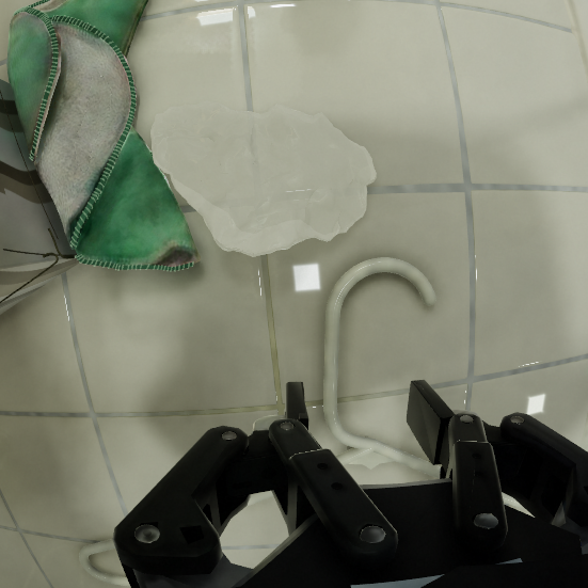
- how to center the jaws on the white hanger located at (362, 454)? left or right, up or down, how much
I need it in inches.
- 1 inch right, 2 inches down
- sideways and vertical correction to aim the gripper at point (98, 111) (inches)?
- 5 inches left, 5 inches up
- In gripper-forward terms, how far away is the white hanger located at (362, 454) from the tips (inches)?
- Approximately 1 inch
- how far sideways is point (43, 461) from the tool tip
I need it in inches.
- 8 inches left
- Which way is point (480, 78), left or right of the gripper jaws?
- Right
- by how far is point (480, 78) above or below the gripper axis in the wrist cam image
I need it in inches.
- 7 inches up
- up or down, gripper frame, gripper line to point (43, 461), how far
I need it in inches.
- 3 inches down
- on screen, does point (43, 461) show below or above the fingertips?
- Below
